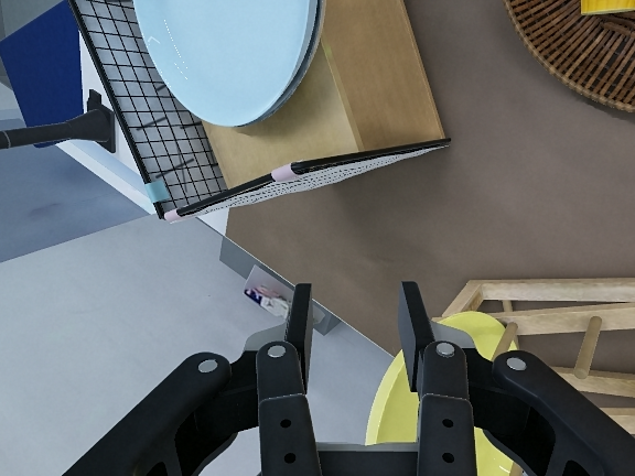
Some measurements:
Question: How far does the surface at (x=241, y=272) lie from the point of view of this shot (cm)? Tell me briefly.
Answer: Maybe 156.7 centimetres.

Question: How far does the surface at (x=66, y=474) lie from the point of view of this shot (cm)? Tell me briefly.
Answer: Maybe 9.4 centimetres.

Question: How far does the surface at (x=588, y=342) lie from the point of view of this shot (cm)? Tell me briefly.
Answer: Maybe 30.4 centimetres.

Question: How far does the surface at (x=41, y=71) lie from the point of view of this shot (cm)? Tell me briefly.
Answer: Maybe 149.7 centimetres.

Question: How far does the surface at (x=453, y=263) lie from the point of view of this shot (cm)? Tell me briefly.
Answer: Maybe 46.4 centimetres.

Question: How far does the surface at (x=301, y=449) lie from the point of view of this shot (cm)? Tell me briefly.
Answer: Maybe 9.2 centimetres.

